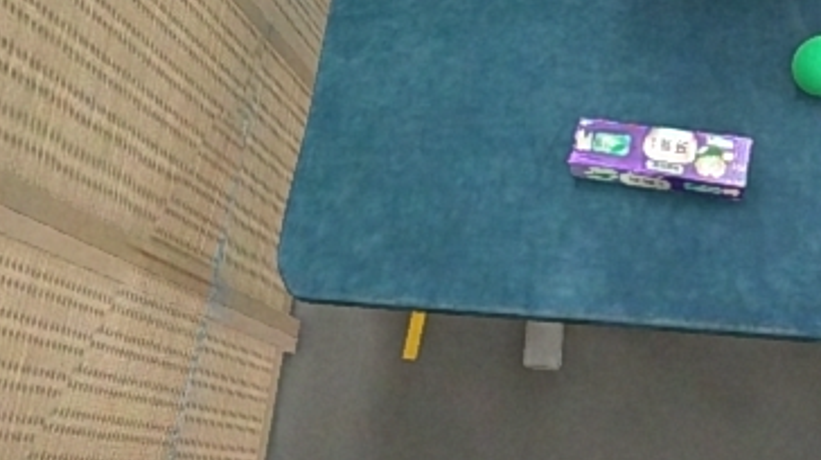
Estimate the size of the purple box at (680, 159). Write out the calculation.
True span: about 18.3 cm
Edges: (573, 145), (746, 169)
Span in pixels = sqrt((746 - 573)^2 + (169 - 145)^2) = 175 px
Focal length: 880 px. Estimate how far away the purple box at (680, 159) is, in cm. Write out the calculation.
Distance = focal length * true span / span in pixels = 880 * 18.3 / 175 = 92.0 cm
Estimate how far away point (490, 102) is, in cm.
104.2
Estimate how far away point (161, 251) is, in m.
1.321
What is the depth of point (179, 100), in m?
1.370
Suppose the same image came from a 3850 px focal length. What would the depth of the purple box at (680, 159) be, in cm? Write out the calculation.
Distance = focal length * true span / span in pixels = 3850 * 18.3 / 175 = 402.6 cm
